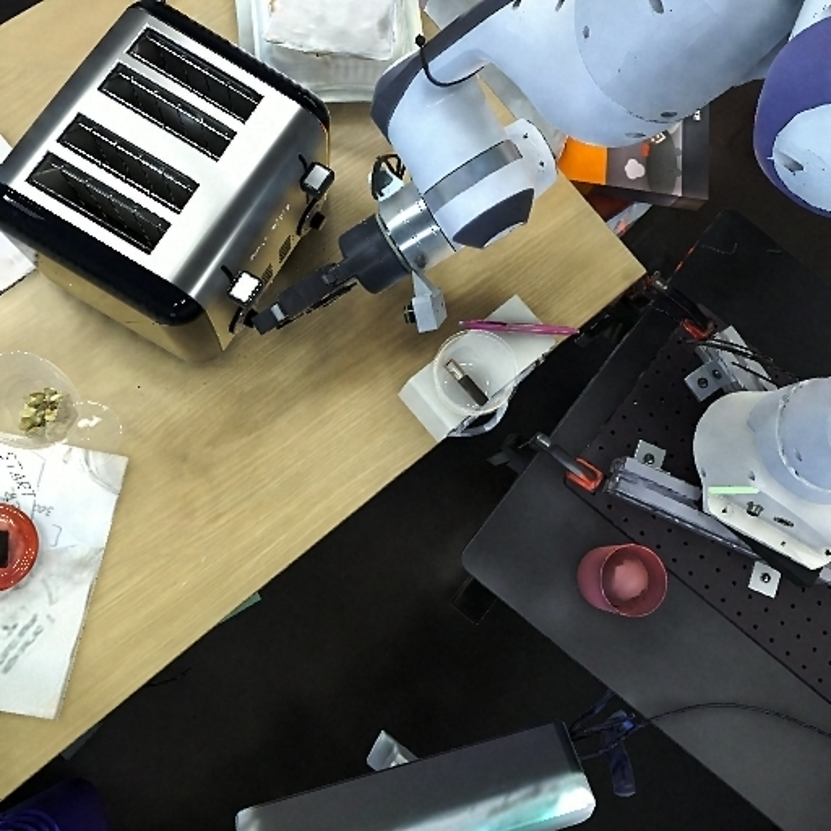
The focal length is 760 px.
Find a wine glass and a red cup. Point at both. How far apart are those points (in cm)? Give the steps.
Wine glass: at (88, 422), depth ≈ 85.0 cm
Red cup: at (594, 560), depth ≈ 87.2 cm
Offset across the image ≈ 59.1 cm
Depth offset = 87.2 - 85.0 = 2.2 cm
Distance = √(offset across the image² + depth offset²) = √(59.1² + 2.2²) = 59.1 cm
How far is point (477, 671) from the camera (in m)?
1.60
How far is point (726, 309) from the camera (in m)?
1.01
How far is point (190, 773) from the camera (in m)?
1.49
